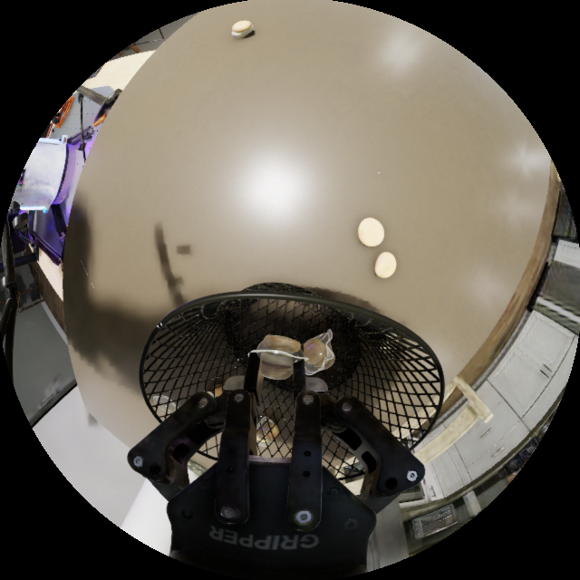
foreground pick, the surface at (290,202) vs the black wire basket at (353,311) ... black wire basket at (353,311)
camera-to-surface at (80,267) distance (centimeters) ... 20
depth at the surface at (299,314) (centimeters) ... 19
